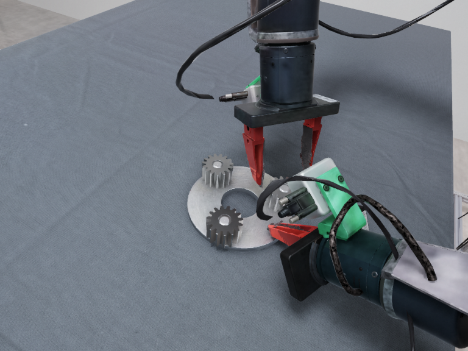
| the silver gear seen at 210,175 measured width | 41 mm |
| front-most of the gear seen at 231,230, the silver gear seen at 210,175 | The gear |
